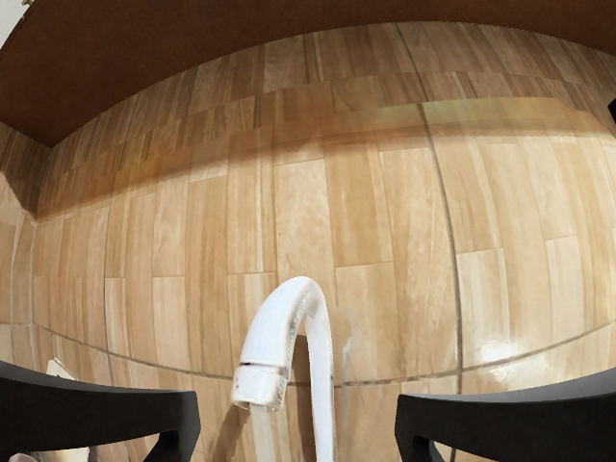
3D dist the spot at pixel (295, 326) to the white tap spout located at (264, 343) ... 2.2 centimeters
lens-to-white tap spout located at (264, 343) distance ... 10.2 centimeters
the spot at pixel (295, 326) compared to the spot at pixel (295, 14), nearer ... the spot at pixel (295, 326)
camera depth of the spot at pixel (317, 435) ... 20.6 centimeters
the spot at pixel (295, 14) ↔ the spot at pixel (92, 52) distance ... 35.5 centimeters
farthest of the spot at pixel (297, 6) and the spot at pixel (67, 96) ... the spot at pixel (67, 96)
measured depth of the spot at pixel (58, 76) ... 29.9 centimeters
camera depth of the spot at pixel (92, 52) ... 28.8 centimeters
